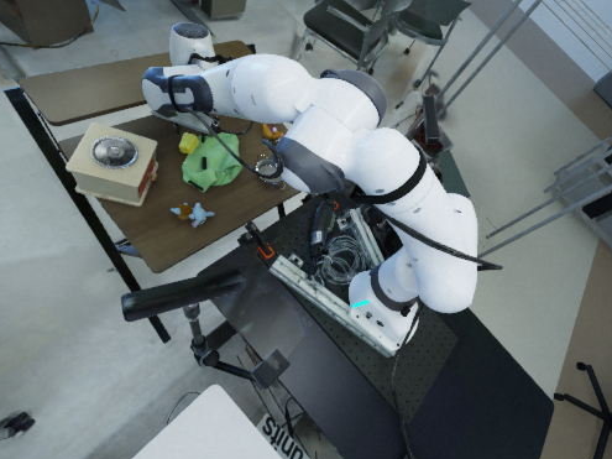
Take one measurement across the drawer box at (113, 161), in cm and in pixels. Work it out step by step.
True span ≈ 17.8 cm
Edges: (103, 197), (122, 131)
Apparent span = √((122 − 103)² + (197 − 131)²) = 69 px
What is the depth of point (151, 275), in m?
1.466
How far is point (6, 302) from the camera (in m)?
1.226
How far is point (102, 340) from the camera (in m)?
1.291
